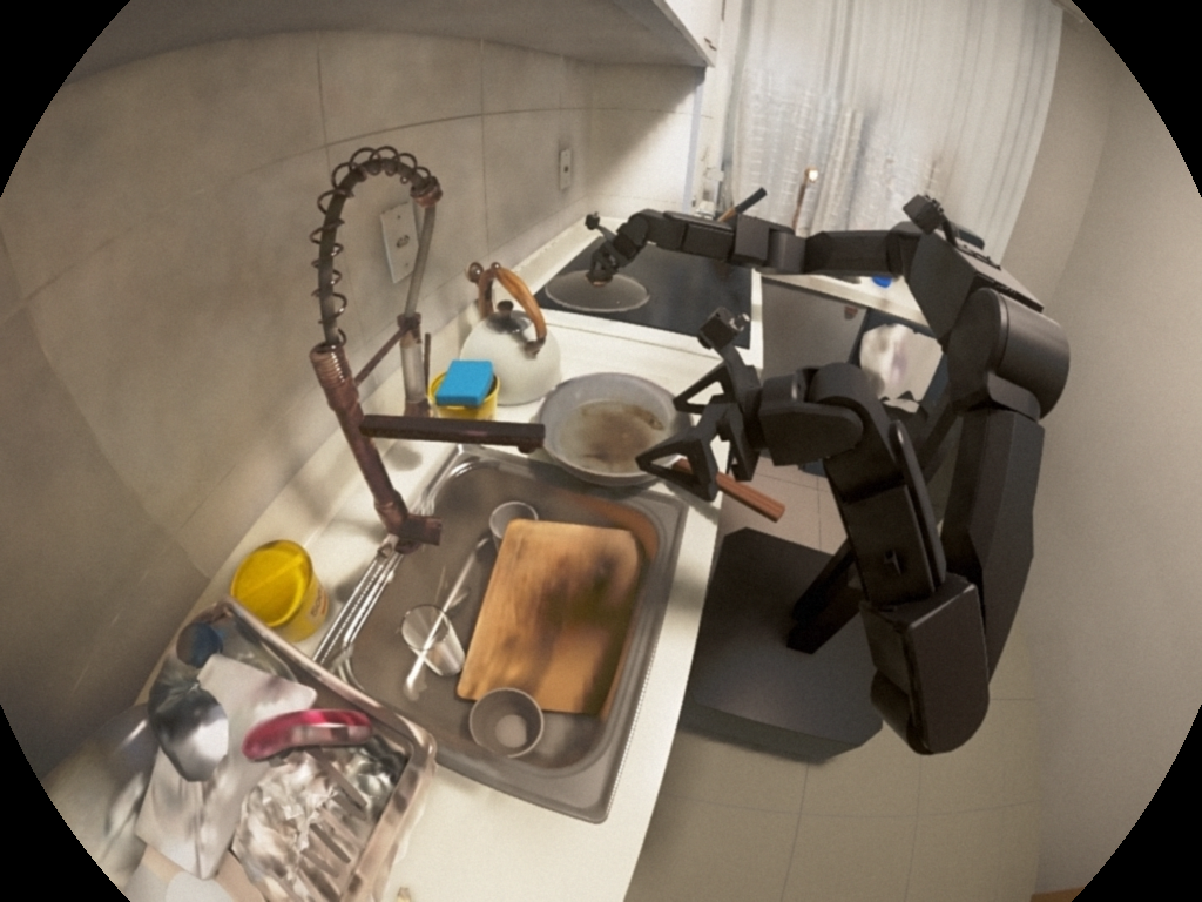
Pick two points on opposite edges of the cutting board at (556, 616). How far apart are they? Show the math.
True size ≈ 21.3 cm
Edges: (483, 598), (625, 634)
Apparent size = sqrt((625 - 483)^2 + (634 - 598)^2) = 146 px
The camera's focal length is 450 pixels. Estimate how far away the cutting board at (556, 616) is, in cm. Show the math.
Distance from the camera = focal length * true size / apparent size = 450 * 21.3 / 146 = 65.7 cm
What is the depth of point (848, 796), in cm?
93.4
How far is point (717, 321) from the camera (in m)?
0.332
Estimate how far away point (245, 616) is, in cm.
35.2
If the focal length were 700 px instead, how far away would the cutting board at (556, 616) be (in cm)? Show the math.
Distance from the camera = focal length * true size / apparent size = 700 * 21.3 / 146 = 102.1 cm
